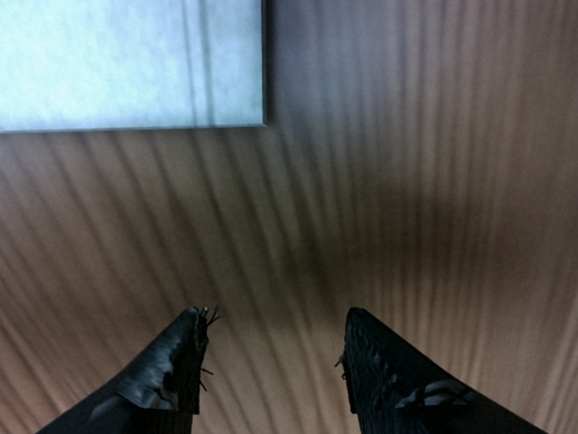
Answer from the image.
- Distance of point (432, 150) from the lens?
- 11.4 cm
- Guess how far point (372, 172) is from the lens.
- 11.5 cm
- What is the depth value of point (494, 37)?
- 10.1 cm
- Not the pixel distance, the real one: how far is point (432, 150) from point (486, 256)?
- 4.7 cm
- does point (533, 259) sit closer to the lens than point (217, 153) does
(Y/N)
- N
